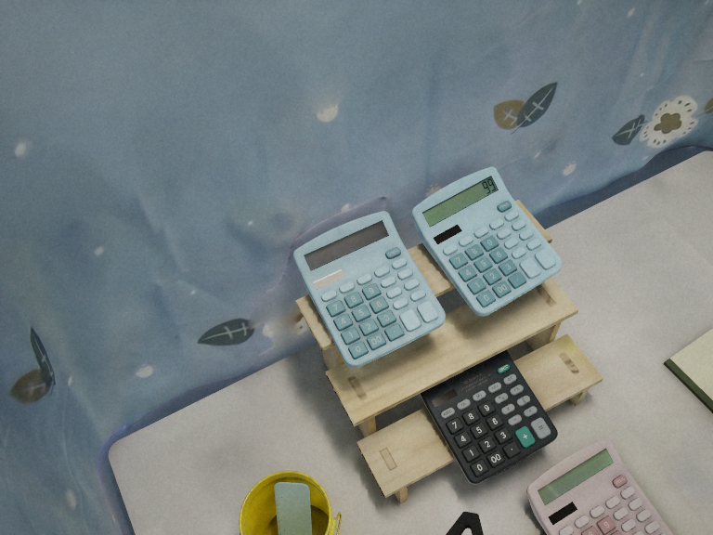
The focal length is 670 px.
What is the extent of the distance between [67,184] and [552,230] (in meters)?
0.70

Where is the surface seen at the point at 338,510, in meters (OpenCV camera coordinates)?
(-0.021, 0.288, 0.793)

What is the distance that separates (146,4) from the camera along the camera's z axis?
46.4cm

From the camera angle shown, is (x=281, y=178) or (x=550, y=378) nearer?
(x=281, y=178)

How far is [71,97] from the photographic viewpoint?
48.8 cm

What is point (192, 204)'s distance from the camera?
24.79 inches

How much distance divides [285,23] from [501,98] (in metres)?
0.30

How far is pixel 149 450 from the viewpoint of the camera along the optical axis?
84.7 cm

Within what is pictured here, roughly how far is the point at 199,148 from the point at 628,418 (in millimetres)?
614

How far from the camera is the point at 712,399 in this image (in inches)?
32.88

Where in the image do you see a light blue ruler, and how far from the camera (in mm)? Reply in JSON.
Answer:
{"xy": [290, 502], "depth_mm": 715}

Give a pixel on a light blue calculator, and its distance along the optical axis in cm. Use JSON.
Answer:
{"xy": [365, 299], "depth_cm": 72.7}

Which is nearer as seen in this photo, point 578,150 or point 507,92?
point 507,92

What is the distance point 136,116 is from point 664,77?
0.71 m

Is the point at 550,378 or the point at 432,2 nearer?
the point at 432,2

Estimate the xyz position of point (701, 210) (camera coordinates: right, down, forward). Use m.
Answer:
(0.521, -0.086, 1.008)

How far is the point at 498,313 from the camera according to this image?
79.7 cm

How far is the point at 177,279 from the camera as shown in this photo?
0.70 metres

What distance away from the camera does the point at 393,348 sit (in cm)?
70.7
